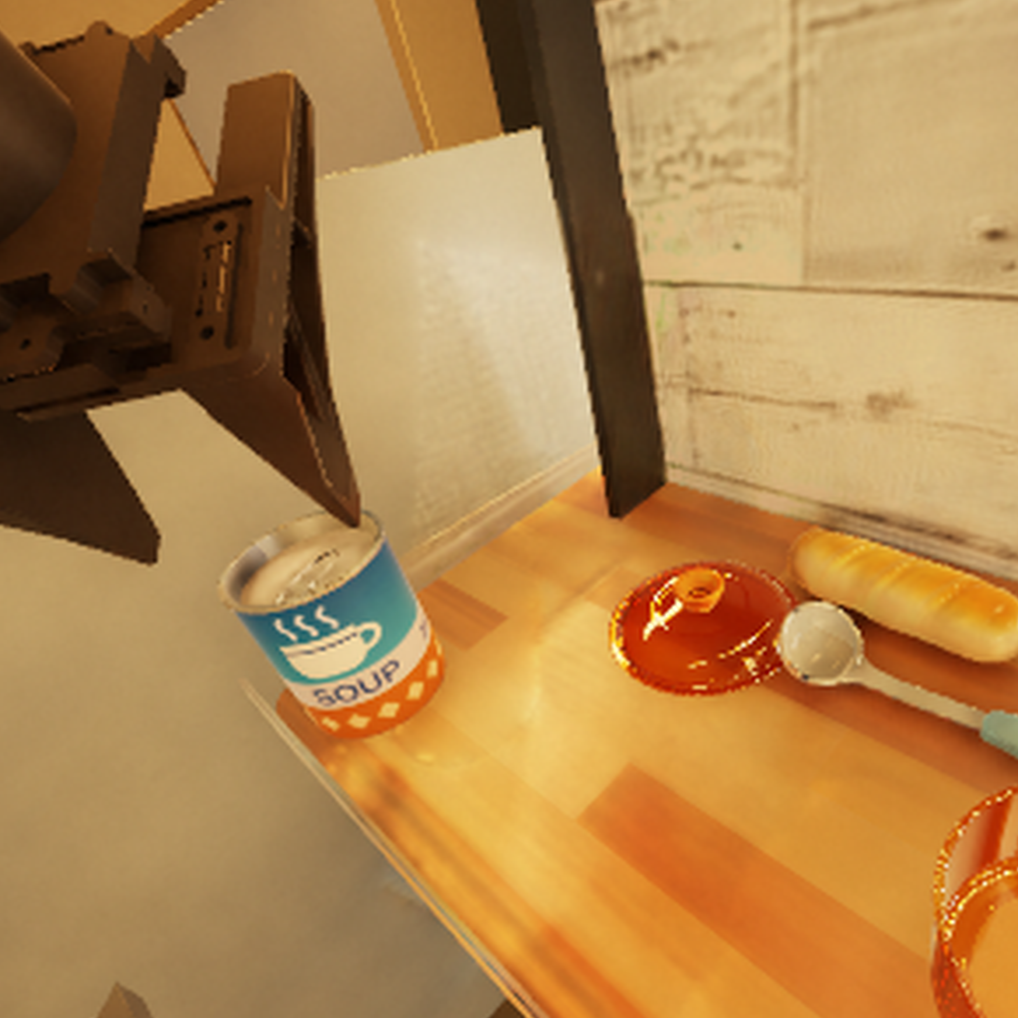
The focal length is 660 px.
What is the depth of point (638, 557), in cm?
35.3
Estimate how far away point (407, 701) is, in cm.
28.8
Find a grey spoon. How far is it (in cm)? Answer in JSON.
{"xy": [816, 648], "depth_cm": 27.2}
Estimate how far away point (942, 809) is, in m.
0.21
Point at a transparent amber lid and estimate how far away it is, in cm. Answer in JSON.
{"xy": [659, 638], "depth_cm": 28.1}
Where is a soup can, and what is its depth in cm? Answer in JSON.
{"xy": [327, 596], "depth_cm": 24.6}
